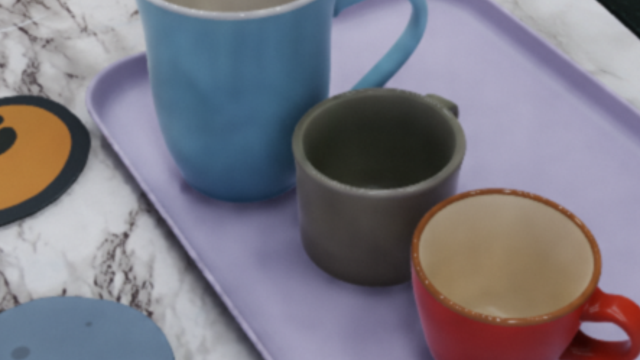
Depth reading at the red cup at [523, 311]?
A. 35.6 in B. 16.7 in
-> B.
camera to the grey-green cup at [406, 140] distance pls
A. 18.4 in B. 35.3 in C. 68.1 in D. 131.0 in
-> A.
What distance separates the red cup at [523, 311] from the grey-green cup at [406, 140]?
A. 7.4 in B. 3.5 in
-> B.
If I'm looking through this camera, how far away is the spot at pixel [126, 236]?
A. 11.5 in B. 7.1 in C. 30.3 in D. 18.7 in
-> D.
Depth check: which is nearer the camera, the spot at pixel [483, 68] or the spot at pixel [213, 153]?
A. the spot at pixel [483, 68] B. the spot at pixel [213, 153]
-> B.
